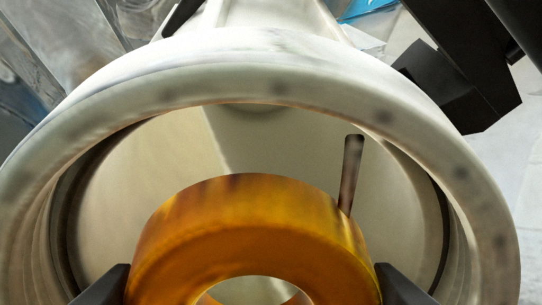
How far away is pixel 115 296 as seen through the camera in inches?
3.80

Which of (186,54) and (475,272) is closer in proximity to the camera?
(186,54)

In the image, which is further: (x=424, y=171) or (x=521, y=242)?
(x=521, y=242)

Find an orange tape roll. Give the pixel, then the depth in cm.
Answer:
(294,215), 9.5 cm

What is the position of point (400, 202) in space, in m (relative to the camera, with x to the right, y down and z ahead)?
(0.036, 0.014, 0.143)

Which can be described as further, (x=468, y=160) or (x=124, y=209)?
(x=124, y=209)

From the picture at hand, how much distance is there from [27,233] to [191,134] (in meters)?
0.13

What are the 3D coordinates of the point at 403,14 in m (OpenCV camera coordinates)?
(0.158, -0.165, 0.622)

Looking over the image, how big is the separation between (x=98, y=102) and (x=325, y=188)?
5.19 inches

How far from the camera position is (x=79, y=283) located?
128 mm

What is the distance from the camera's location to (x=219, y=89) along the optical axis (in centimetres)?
8.3

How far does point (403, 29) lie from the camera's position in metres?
0.61

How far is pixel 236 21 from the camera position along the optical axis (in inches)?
6.09

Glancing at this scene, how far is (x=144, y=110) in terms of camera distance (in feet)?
0.28

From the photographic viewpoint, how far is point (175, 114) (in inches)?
8.80

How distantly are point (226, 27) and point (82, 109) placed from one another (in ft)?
0.10

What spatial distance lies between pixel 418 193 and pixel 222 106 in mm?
173

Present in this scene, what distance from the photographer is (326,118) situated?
24.1cm
